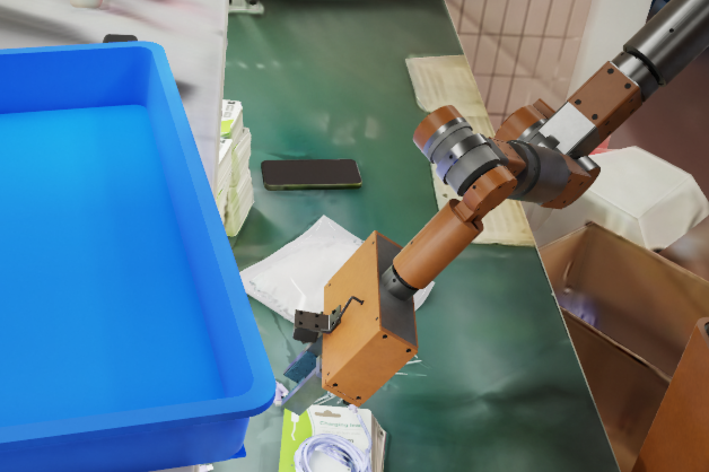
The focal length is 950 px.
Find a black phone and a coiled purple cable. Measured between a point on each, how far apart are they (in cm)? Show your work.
Black phone: at (326, 178), depth ~ 150.4 cm
Coiled purple cable: at (349, 449), depth ~ 102.5 cm
Offset across the image ~ 38.1 cm
Depth offset = 150.4 - 102.5 = 47.9 cm
Straight-line distance = sqrt(offset across the image**2 + depth offset**2) = sqrt(38.1**2 + 47.9**2) = 61.2 cm
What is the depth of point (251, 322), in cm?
49.2
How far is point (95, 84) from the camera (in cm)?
75.2
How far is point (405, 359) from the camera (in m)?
0.847
